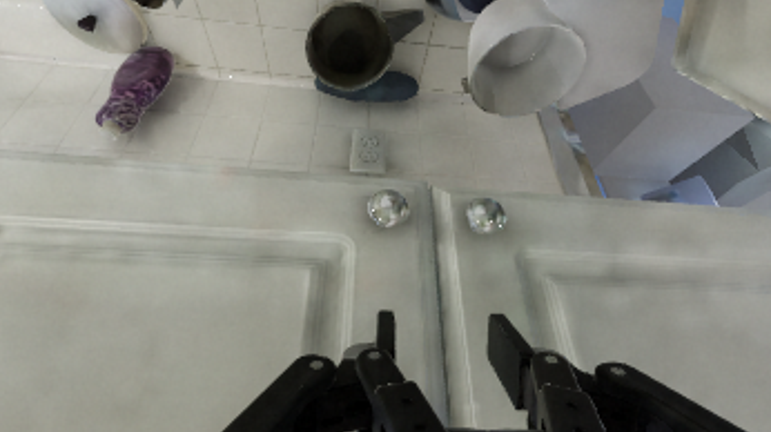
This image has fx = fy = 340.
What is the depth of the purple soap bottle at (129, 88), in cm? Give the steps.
True size ≈ 8.8 cm
Edges: (113, 77), (150, 104)
Size in the image = √((150 - 113)² + (104 - 77)²) = 46 px
Distance = focal length × true size / size in the image = 340 × 8.8 / 46 = 65.0 cm
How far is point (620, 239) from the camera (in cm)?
29.1
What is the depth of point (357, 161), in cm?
68.5
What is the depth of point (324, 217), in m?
0.266
